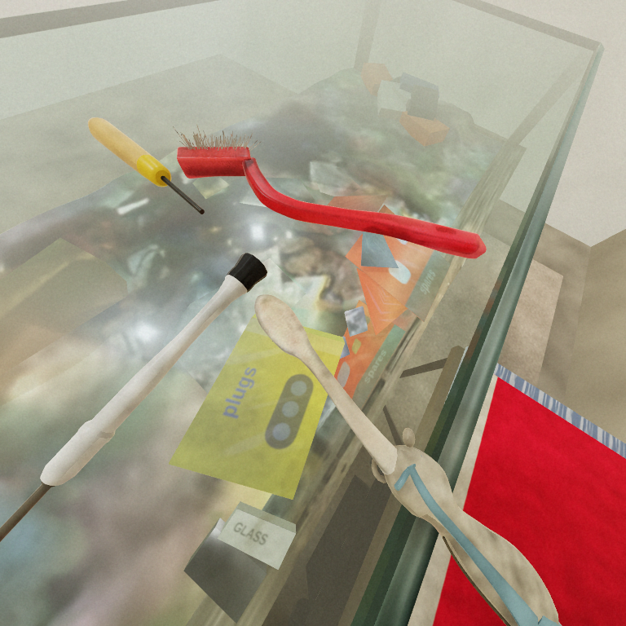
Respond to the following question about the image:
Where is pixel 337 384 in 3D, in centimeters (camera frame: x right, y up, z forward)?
(0.9, -2.5, 7.3)

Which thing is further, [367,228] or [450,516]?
[367,228]

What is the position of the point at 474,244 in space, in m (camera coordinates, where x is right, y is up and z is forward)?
(0.088, 0.037, 0.112)

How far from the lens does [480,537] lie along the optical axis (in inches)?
2.48

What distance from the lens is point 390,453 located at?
6.7 cm

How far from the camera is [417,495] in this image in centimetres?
6.2

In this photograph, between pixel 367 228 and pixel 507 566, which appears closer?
pixel 507 566

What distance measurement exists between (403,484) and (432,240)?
0.360ft

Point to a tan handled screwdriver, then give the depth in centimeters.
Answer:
[123,148], 11.3 centimeters

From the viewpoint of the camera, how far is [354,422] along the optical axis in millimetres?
68

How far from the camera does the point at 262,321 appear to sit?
76 mm

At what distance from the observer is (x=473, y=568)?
0.060m

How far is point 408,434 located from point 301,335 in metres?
0.050

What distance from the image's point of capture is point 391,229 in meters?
0.111

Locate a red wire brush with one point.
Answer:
(288, 206)

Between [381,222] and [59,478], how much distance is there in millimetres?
154

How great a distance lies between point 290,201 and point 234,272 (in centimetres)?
4.8

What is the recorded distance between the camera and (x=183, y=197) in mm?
109
